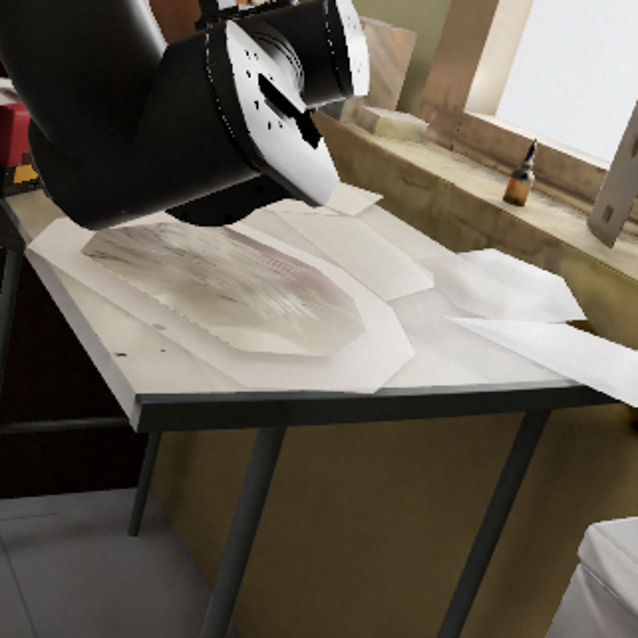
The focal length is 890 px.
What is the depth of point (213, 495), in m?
1.73
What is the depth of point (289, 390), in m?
0.65
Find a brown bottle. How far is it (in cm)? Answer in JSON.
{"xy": [521, 191], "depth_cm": 115.1}
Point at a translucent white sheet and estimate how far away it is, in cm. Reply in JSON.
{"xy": [470, 289], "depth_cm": 94.2}
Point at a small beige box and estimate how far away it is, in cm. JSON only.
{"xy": [390, 122], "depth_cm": 139.5}
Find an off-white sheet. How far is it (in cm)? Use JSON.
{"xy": [352, 239], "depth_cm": 103.9}
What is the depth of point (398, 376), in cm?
71.8
